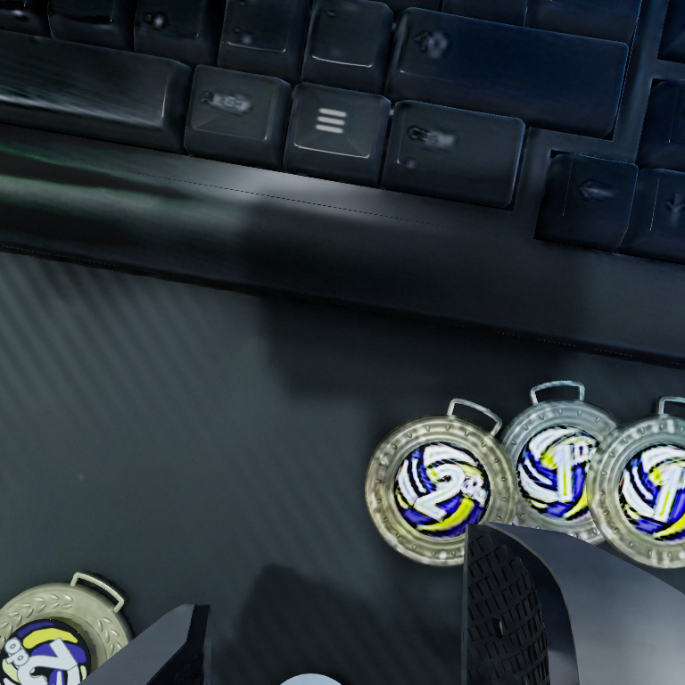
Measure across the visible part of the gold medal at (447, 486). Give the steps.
True size ≈ 3.6 cm
Opposite edges: (373, 523), (509, 456)
Size in pixels = √((509 − 373)² + (523 − 456)²) = 152 px
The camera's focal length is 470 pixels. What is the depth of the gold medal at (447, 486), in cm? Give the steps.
Distance = focal length × true size ÷ size in pixels = 470 × 3.6 ÷ 152 = 11.1 cm
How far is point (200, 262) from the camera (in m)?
0.11
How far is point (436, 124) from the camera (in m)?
0.10
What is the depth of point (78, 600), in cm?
11.2
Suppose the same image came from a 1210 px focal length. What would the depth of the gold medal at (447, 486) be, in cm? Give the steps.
Distance = focal length × true size ÷ size in pixels = 1210 × 3.6 ÷ 152 = 28.7 cm
